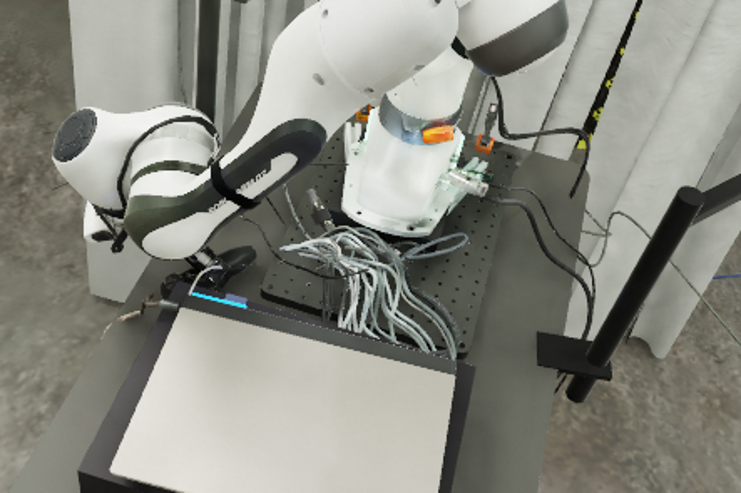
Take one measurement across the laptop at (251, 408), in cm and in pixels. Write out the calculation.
True span ≈ 33.9 cm
Endpoints: (148, 381), (442, 460)
Span in pixels = √((442 - 148)² + (460 - 381)²) = 304 px
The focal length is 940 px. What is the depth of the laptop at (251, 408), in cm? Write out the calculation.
Distance from the camera = focal length · true span / span in pixels = 940 · 33.9 / 304 = 104.8 cm
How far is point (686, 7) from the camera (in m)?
1.736
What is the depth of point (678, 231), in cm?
110.2
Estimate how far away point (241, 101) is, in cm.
191.1
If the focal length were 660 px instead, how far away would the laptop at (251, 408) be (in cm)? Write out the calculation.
Distance from the camera = focal length · true span / span in pixels = 660 · 33.9 / 304 = 73.6 cm
